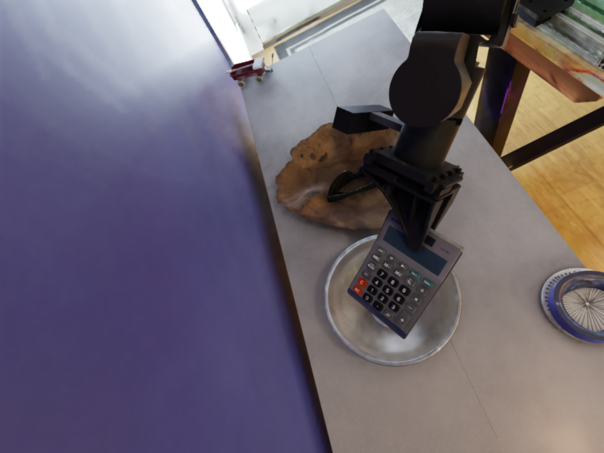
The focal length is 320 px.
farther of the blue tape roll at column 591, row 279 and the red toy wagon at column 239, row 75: the red toy wagon
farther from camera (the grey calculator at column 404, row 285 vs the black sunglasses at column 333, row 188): the black sunglasses
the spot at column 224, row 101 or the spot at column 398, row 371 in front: the spot at column 398, row 371
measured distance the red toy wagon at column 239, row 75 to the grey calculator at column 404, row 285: 29 inches
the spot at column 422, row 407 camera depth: 18 inches
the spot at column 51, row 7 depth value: 12 inches
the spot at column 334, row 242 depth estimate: 25 inches
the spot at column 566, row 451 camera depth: 16 inches
